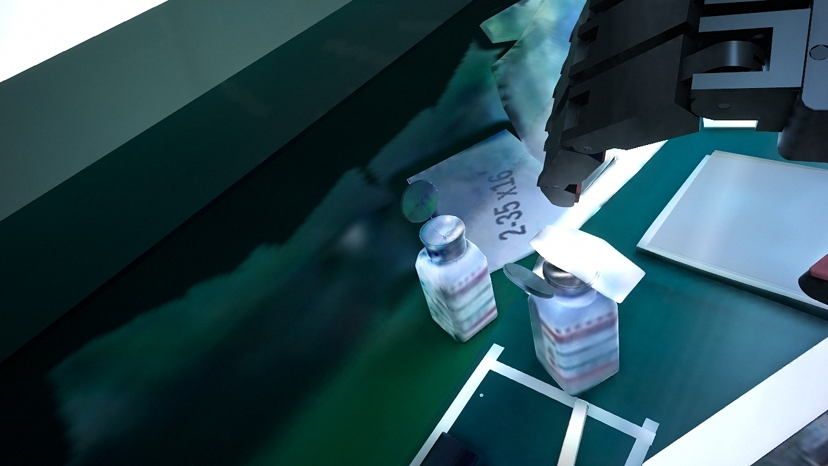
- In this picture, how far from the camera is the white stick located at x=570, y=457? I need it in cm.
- 37.2 centimeters.
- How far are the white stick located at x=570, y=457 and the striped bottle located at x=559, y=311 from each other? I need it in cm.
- 11.0 centimeters.
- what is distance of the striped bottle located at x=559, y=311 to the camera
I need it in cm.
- 35.9 centimeters.
